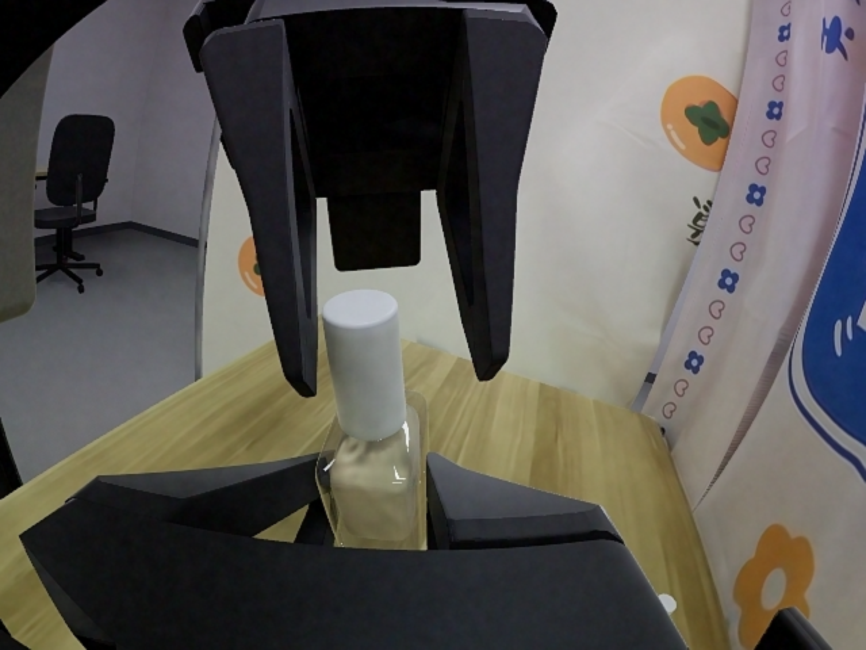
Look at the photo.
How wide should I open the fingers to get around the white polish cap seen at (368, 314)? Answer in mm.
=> 14 mm
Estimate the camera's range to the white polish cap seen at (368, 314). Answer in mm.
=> 79 mm
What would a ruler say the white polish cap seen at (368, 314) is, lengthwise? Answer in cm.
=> 3.2 cm
